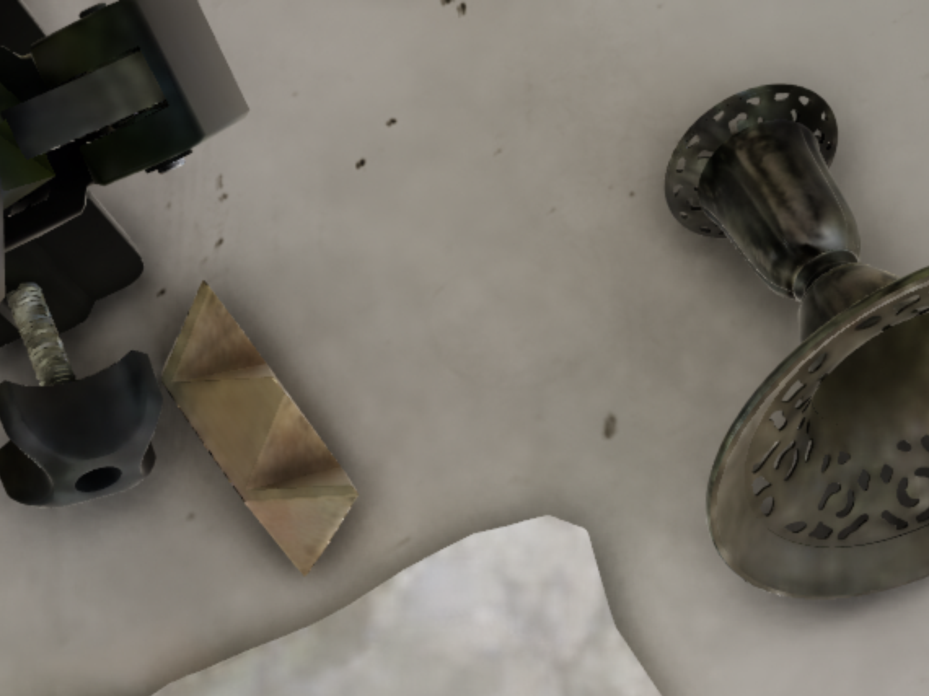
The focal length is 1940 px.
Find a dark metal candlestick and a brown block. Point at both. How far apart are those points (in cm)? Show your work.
Dark metal candlestick: at (898, 387), depth ≈ 40.3 cm
Brown block: at (224, 416), depth ≈ 42.4 cm
Offset in the image plane ≈ 14.5 cm
Depth offset = 42.4 - 40.3 = 2.1 cm
Total distance = √(offset in the image plane² + depth offset²) = √(14.5² + 2.1²) = 14.7 cm
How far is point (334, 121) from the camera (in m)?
0.468
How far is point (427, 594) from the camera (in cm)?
41.9
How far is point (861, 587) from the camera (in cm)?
40.9
